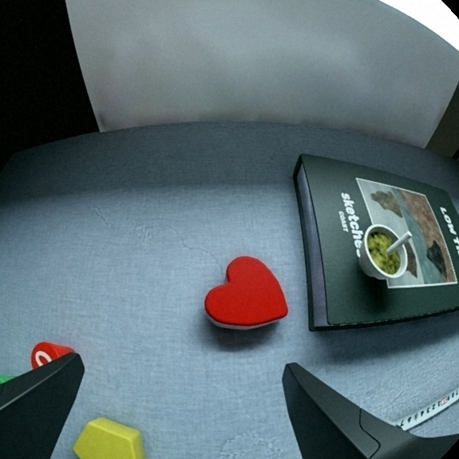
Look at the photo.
Measured against the claw, the small white bowl at 388,251 lies right.
You point straight at the red heart at 247,293 after moving 3.7 centimeters to the right and 0.2 centimeters up.
The straight-line distance between the gripper tips and the dark green book at 448,260 is 26.4 centimeters.
